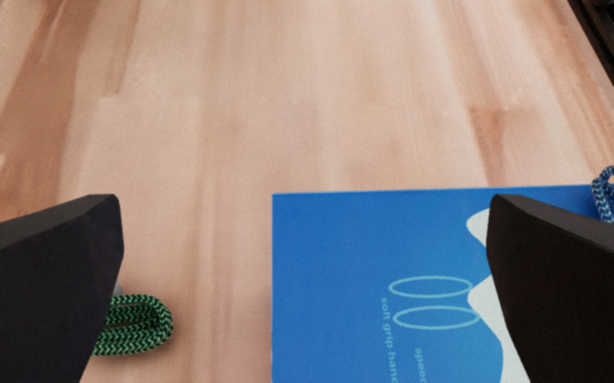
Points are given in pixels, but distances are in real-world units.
Going straight from the spot at pixel (606, 179) to the spot at pixel (379, 300) covers 10.2 cm.
As far as I can tell, the spot at pixel (40, 88) is 38.9 cm from the camera.
Taking depth into account, the spot at pixel (278, 63) and the spot at pixel (40, 88) are 14.9 cm apart.
Depth-wise, the spot at pixel (278, 63) exceeds the spot at pixel (606, 179) by 16.4 cm.
